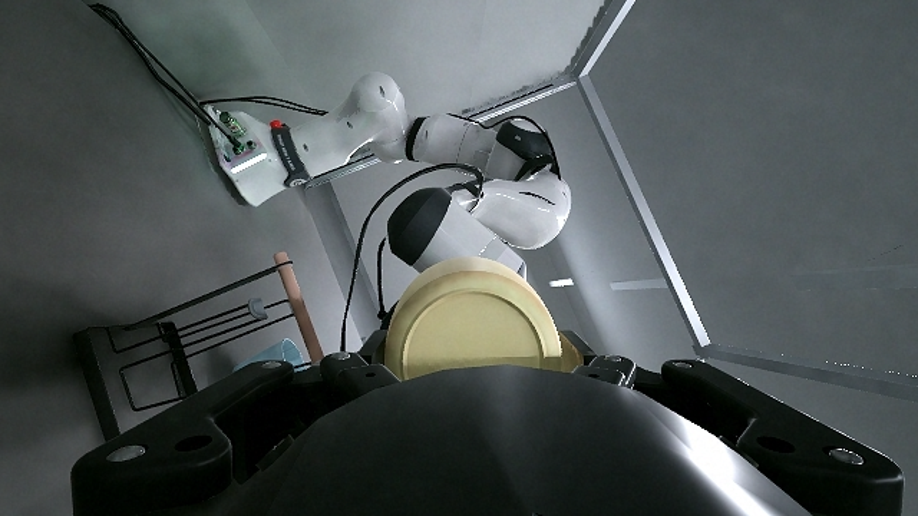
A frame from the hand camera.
Need to align with the black cup holder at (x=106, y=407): what's my horizontal and vertical correction?
A: right by 31.1 centimeters and up by 11.2 centimeters B: left by 31.1 centimeters and up by 11.2 centimeters C: right by 31.1 centimeters and down by 11.2 centimeters D: left by 31.1 centimeters and down by 11.2 centimeters

D

how far is the black cup holder in front of gripper along the direction its pointing
A: 20.0 centimeters B: 42.7 centimeters

A

